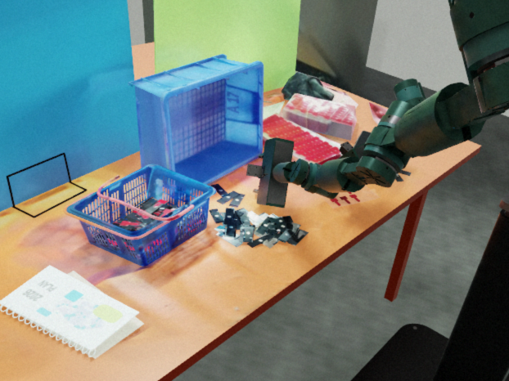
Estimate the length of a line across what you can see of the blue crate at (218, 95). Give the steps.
True size ~ 29.2 cm
Edges: (193, 63), (212, 181)
Size in the image = sqrt((212 - 193)**2 + (181 - 63)**2) = 120 px
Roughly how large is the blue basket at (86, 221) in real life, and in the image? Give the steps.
True size ~ 25.4 cm
Edges: (92, 244), (196, 180)
Size in the image = sqrt((196 - 92)**2 + (244 - 180)**2) = 122 px
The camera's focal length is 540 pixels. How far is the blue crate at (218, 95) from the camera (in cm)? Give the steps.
Depth = focal length * true size / size in the image = 540 * 29.2 / 120 = 131.4 cm
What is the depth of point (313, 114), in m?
1.67
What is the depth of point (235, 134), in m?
1.51
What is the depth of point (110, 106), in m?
1.29
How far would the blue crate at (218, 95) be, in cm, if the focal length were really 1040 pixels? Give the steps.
Depth = focal length * true size / size in the image = 1040 * 29.2 / 120 = 253.1 cm
